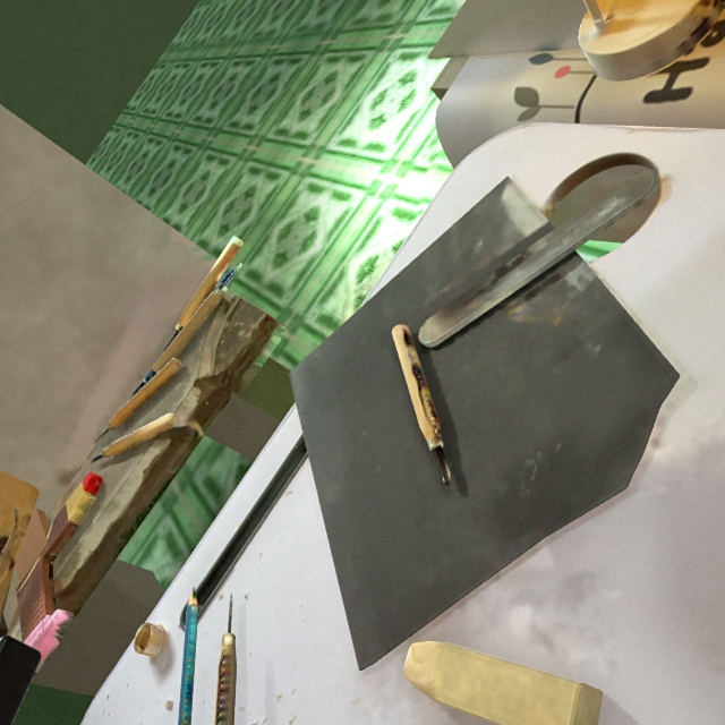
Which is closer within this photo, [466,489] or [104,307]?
[466,489]

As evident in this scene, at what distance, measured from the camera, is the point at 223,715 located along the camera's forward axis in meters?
0.43

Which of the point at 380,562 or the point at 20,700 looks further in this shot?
the point at 380,562

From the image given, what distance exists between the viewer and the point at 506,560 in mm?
358

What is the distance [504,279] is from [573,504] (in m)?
0.16

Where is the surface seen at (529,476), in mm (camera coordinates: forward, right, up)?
(374, 90, -61)

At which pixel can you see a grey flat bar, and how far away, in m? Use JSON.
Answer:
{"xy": [551, 252], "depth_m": 0.437}

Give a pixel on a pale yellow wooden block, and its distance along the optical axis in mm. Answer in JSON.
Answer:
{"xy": [512, 697], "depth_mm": 301}

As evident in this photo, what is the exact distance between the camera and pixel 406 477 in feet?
1.42

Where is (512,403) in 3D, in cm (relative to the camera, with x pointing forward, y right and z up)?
(40.6, 8.8, -2.4)

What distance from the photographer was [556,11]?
60.0 centimetres

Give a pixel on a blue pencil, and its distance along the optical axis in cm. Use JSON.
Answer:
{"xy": [193, 615], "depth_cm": 44.5}

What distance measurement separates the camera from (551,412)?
38.4cm

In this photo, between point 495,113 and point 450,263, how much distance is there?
0.18 meters

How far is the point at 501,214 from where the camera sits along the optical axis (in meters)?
0.49

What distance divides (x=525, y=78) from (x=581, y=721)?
49.8 centimetres

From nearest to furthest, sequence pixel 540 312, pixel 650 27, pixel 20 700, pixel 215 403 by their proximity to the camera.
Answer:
pixel 20 700 → pixel 540 312 → pixel 650 27 → pixel 215 403

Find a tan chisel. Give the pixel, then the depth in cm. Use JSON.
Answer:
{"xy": [229, 670], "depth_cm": 44.7}

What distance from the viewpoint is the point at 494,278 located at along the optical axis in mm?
460

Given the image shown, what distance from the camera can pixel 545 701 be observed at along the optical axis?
11.46 inches

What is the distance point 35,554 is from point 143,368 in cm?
20.3
